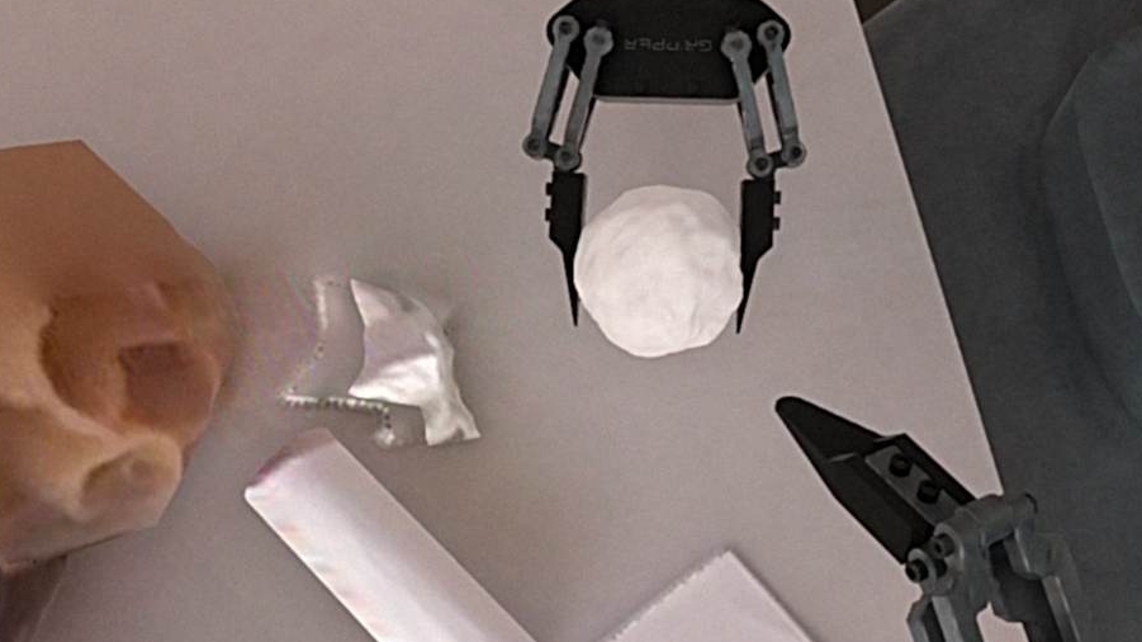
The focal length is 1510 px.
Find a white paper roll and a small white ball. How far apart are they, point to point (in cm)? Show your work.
White paper roll: pixel (422, 589), depth ≈ 56.2 cm
Small white ball: pixel (640, 293), depth ≈ 56.4 cm
Offset across the image ≈ 13.7 cm
Depth offset = 56.4 - 56.2 = 0.2 cm
Straight-line distance = √(offset across the image² + depth offset²) = √(13.7² + 0.2²) = 13.7 cm
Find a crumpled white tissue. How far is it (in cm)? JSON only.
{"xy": [417, 352], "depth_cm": 62.5}
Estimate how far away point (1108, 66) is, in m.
0.824
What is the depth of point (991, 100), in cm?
91.0
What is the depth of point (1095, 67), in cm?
82.7
